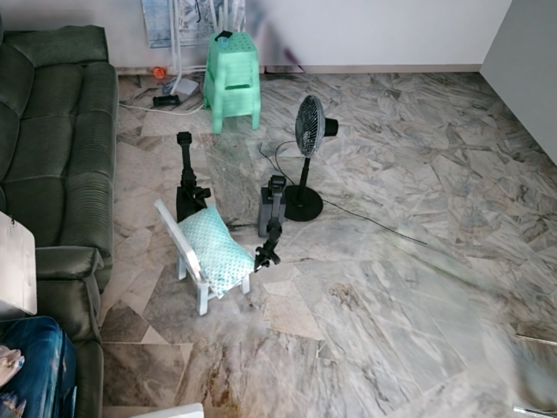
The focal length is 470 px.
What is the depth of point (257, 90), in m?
3.489
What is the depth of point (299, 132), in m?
2.668
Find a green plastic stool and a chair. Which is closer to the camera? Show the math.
Green plastic stool: at (221, 80), depth ≈ 333.3 cm
Chair: at (178, 237), depth ≈ 212.7 cm
Comparison: 212.7 < 333.3
Closer: chair
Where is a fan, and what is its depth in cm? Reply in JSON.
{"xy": [305, 197], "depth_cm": 322.8}
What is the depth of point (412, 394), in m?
2.426
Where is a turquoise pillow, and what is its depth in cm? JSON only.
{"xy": [217, 245], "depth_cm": 231.7}
